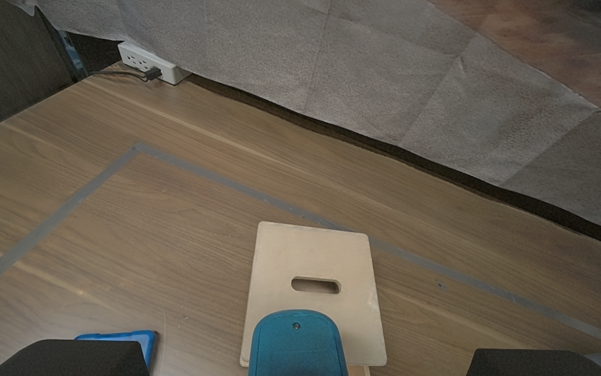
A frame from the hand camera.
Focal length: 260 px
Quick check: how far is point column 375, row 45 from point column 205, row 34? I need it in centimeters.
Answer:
33.2 cm
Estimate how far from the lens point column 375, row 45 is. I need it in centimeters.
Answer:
43.8 cm
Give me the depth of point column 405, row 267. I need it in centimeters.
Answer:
46.3 cm
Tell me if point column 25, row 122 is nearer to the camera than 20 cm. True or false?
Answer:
false
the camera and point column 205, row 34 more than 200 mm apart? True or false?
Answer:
true
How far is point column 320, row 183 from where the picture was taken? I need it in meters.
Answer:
0.537 m
